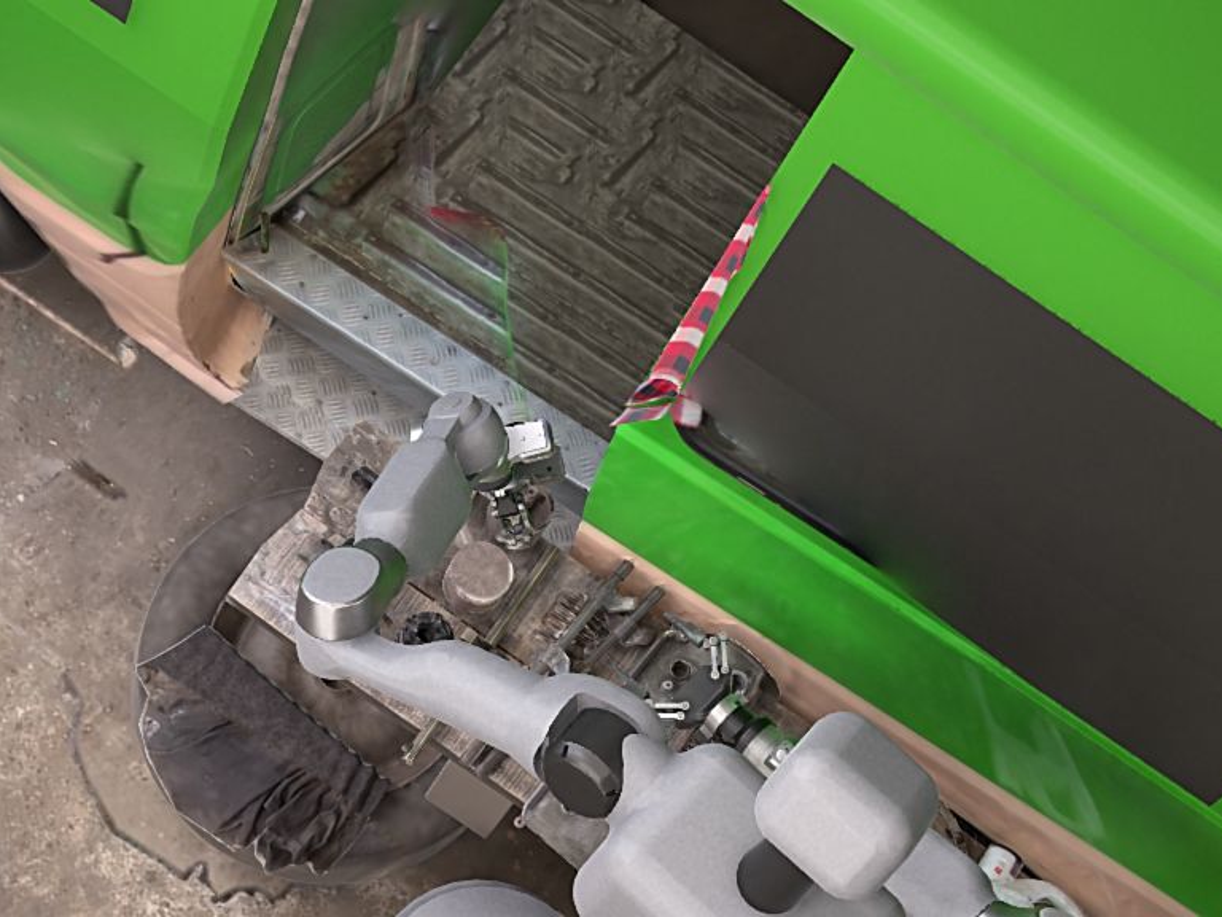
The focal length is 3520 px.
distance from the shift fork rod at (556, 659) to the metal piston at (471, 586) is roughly 0.4 feet
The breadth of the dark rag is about 0.7 feet.
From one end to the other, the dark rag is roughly 1.2 feet.
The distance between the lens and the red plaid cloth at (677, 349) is 12.7 feet.
